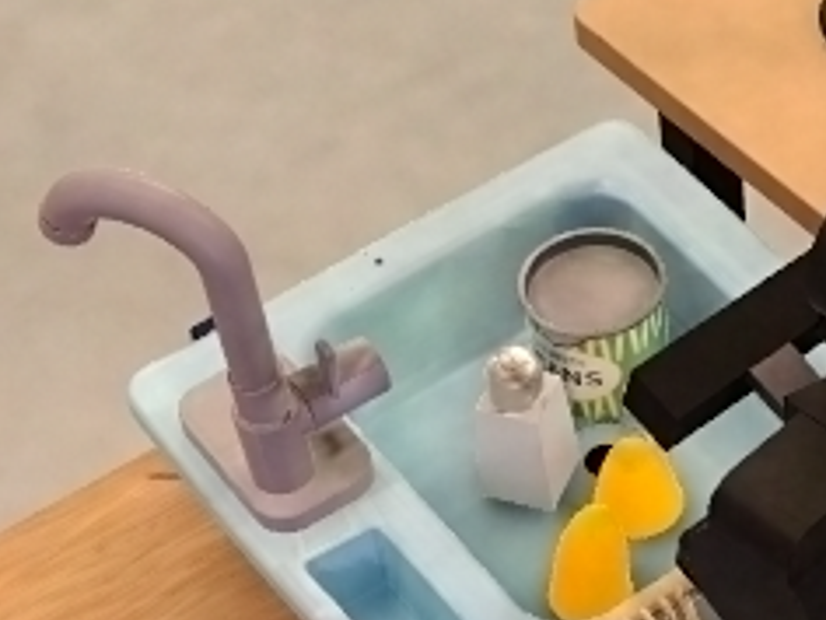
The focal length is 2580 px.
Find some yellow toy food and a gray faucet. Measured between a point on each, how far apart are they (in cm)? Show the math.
Yellow toy food: at (638, 460), depth ≈ 109.2 cm
Gray faucet: at (362, 380), depth ≈ 103.9 cm
Difference across the image ≈ 11.3 cm
Depth difference = 109.2 - 103.9 = 5.3 cm
Distance = √(difference across the image² + depth difference²) = √(11.3² + 5.3²) = 12.5 cm
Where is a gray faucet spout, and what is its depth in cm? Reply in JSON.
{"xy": [197, 225], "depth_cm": 94.6}
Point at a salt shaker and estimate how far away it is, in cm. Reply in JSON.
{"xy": [526, 425], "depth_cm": 108.5}
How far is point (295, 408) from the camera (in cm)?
102.6
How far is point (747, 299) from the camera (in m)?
0.942
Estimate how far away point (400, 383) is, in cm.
116.7
